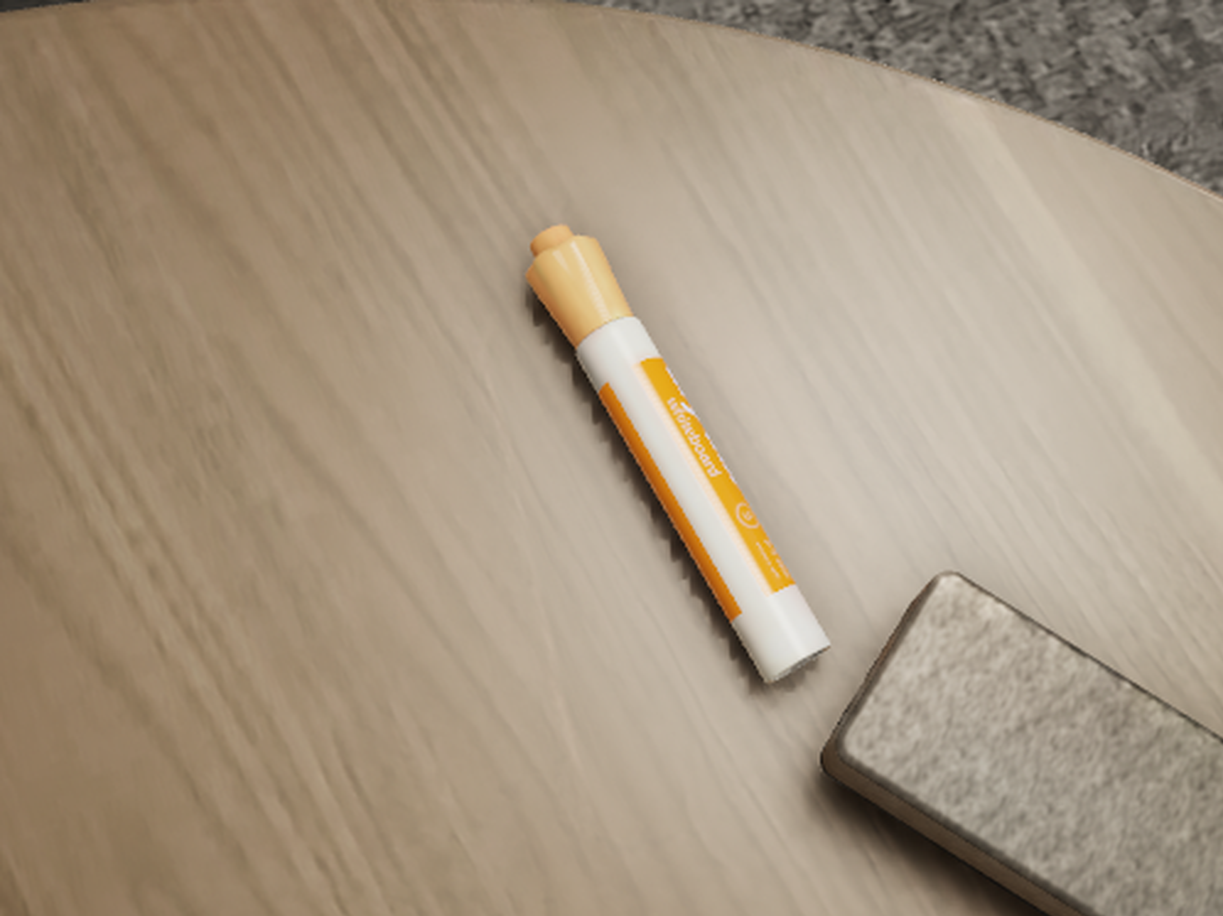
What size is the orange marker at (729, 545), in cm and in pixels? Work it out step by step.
Actual span ≈ 9.3 cm
Endpoints: (601, 326), (800, 667)
Span in pixels = √((800 − 601)² + (667 − 326)²) = 395 px
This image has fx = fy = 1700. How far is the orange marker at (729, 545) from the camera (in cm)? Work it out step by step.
Distance from the camera = focal length × actual span / span in pixels = 1700 × 9.3 / 395 = 40.0 cm
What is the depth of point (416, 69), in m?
0.43
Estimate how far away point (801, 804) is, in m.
0.40
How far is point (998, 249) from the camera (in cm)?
43.9
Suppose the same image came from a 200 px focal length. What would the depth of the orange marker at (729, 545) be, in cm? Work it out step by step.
Distance from the camera = focal length × actual span / span in pixels = 200 × 9.3 / 395 = 4.7 cm
